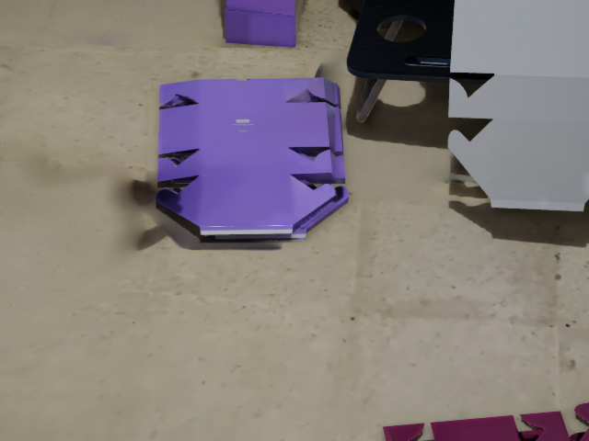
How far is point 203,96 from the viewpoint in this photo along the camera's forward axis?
11.320 ft

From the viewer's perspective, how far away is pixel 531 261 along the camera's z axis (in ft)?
10.353

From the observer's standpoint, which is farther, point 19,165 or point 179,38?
point 179,38

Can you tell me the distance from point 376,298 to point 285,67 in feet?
2.212

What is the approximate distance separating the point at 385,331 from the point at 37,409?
57.9 cm

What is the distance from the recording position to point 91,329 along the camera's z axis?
3009mm

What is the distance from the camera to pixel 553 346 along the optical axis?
2996mm

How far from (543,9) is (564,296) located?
1.595 ft

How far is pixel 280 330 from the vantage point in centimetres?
301.5

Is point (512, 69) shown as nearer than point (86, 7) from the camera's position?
Yes

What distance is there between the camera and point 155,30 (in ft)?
12.024

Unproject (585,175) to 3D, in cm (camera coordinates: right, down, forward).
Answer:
(49.1, -7.5, 310.9)

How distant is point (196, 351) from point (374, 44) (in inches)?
27.65

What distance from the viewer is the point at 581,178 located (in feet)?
10.206

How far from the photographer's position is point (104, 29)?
3.664 meters

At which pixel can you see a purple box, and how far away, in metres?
[267, 35], 3.615 metres

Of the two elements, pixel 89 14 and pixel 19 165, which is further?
pixel 89 14

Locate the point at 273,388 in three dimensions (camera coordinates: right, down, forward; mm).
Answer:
(-33, 265, 2914)
